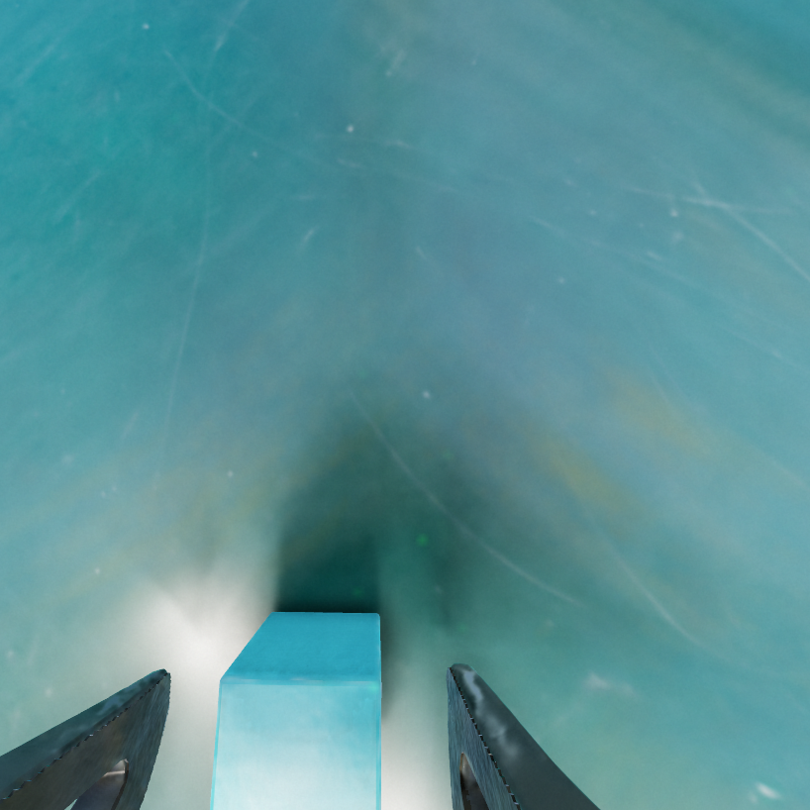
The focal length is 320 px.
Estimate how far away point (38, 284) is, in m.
0.103
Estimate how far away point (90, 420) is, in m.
0.096
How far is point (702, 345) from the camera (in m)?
0.097
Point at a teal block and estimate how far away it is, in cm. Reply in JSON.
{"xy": [317, 753], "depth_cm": 5.5}
